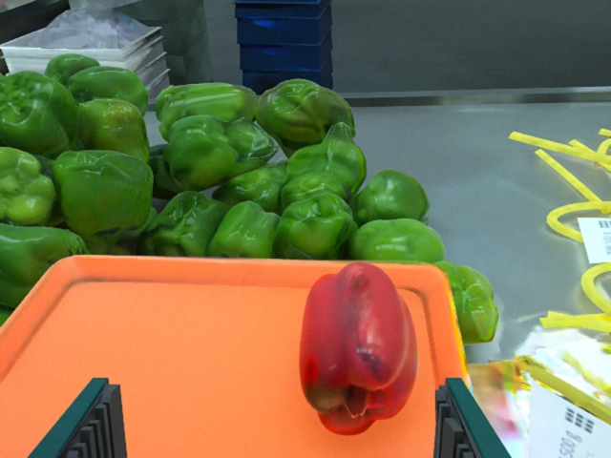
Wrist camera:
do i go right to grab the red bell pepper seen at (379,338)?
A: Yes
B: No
A
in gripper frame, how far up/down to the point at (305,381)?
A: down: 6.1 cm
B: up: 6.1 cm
A
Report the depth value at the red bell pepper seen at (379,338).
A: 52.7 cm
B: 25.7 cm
B
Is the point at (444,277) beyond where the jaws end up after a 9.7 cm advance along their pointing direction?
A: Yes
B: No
A
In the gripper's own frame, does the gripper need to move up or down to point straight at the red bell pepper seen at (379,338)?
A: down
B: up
A
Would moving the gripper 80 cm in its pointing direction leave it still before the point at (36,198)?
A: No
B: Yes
A
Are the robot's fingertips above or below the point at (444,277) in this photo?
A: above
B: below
B
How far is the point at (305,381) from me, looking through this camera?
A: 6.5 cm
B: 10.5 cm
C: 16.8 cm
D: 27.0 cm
D
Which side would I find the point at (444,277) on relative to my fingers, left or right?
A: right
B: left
A
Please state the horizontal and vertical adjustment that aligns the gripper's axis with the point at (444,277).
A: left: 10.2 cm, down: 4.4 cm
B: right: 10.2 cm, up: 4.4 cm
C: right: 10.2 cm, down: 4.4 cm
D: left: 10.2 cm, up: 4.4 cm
C
